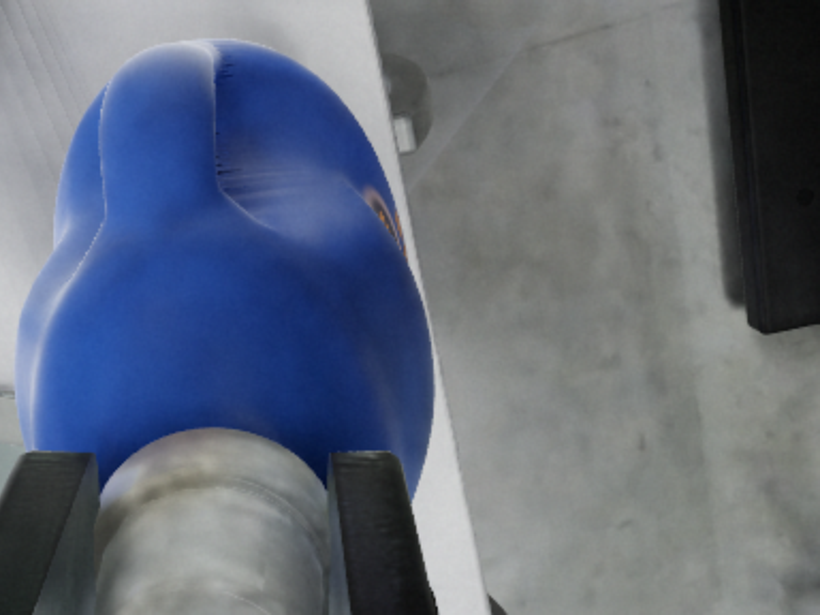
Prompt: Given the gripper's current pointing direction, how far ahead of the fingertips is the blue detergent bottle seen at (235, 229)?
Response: Looks like 1.9 cm.

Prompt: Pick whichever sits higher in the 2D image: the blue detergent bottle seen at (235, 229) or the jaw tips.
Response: In the 2D image, the blue detergent bottle seen at (235, 229) appears higher than the jaw tips.

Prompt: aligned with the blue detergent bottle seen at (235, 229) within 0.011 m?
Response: No

